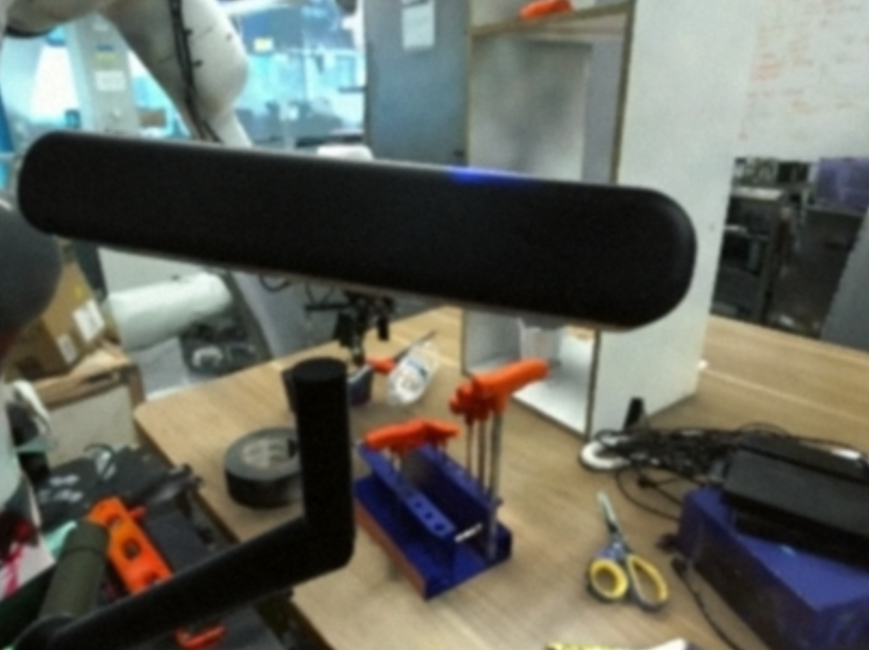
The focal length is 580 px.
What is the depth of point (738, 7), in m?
0.811
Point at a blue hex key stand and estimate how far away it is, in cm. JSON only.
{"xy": [448, 532], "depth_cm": 60.9}
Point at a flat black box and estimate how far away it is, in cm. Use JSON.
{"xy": [852, 491], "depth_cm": 60.1}
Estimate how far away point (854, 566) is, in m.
0.554
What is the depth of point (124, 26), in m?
0.604
